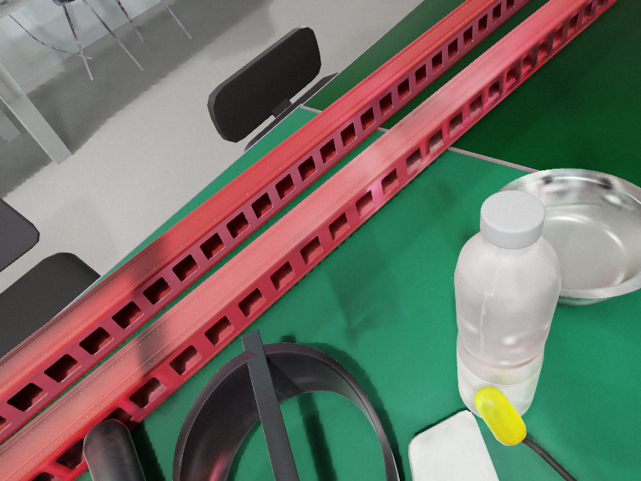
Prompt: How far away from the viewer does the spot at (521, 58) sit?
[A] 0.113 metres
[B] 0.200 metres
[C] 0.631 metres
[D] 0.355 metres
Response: C

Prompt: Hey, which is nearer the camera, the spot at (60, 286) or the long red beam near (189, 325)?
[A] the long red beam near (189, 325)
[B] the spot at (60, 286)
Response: A

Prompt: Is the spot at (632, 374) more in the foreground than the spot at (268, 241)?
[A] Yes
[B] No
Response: A

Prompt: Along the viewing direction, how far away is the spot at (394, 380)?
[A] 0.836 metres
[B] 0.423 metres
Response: B

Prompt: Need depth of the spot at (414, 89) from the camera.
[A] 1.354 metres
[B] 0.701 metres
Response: B

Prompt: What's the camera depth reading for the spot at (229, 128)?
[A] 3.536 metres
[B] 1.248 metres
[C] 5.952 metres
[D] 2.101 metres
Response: B

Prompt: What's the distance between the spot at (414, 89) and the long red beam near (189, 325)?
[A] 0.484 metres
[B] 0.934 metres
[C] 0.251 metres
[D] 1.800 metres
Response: A

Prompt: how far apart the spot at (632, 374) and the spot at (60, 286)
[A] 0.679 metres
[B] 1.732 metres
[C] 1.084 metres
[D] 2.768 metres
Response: C

